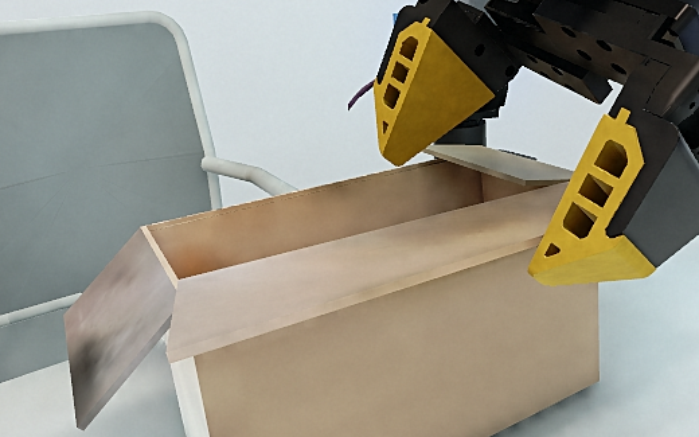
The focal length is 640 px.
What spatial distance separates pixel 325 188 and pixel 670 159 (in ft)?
0.732

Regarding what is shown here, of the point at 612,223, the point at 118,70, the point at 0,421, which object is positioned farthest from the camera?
the point at 118,70

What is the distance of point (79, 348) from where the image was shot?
28.0 centimetres

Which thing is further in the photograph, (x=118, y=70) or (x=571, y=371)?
(x=118, y=70)

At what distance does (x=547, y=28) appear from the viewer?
0.234 meters

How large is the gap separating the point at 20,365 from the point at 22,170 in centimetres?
31.8

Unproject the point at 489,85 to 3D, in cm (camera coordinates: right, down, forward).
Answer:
(6.8, -6.5, 30.6)

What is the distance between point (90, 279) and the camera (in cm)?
114.4

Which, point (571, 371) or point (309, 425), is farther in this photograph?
point (571, 371)

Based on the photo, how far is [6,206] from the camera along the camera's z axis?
3.468 ft

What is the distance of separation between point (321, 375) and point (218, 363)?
4.8cm

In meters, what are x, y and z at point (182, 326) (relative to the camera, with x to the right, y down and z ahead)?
(-0.047, 0.031, 0.183)

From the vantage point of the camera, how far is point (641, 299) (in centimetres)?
47.2

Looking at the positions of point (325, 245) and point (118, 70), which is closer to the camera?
point (325, 245)

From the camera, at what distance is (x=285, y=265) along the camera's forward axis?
9.31 inches

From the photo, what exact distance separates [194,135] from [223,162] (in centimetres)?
8.1

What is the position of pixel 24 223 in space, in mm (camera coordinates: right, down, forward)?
(-541, 9, 1077)

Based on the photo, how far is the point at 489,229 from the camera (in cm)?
24.8

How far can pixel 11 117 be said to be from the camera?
1.048 m

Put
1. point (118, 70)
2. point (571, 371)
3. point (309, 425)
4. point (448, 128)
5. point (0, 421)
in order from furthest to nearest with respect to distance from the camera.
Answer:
1. point (118, 70)
2. point (0, 421)
3. point (571, 371)
4. point (448, 128)
5. point (309, 425)

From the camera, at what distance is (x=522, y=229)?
0.241 m

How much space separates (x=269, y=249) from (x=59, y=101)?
2.835ft

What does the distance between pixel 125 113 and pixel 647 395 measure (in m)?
0.999
